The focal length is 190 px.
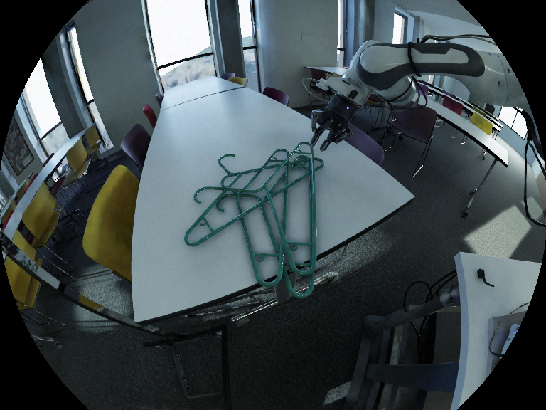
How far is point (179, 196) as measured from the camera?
1.593ft

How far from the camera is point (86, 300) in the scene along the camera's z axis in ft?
0.858

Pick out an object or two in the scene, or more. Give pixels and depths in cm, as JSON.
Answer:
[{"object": "green hanger", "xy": [314, 216], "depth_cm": 38.2}, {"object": "clothes rack", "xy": [225, 331], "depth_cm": 71.5}]

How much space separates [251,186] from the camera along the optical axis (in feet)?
1.612

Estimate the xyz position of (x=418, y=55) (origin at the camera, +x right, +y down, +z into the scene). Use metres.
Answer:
(0.243, -0.250, 0.177)

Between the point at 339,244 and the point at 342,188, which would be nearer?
the point at 339,244

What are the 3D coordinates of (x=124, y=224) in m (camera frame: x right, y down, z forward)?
(-0.631, 0.083, 0.633)

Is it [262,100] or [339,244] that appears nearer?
[339,244]

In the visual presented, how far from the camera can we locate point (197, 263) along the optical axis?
1.138 feet

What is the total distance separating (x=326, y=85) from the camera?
0.451 metres

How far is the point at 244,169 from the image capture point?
1.788 feet

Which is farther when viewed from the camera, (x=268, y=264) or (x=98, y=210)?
(x=98, y=210)

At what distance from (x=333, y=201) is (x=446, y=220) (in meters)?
1.620

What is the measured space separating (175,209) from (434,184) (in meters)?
2.292

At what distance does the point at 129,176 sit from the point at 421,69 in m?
1.022

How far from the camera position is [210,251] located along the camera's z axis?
0.365 metres

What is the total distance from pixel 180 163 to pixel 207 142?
0.500ft

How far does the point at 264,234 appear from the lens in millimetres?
388
